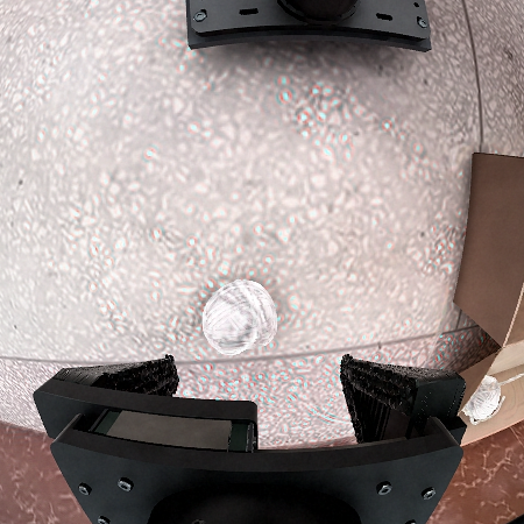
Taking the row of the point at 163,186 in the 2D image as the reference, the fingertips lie below it.
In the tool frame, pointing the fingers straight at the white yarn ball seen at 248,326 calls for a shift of 11 millimeters to the left and 12 millimeters down.
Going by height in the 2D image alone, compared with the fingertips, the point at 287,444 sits lower.
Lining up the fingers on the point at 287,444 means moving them 40 millimeters to the right and 274 millimeters down.
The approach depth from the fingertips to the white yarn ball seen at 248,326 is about 100 millimeters.
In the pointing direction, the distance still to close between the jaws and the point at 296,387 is 200 millimeters.
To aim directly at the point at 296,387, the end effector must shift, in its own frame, down.
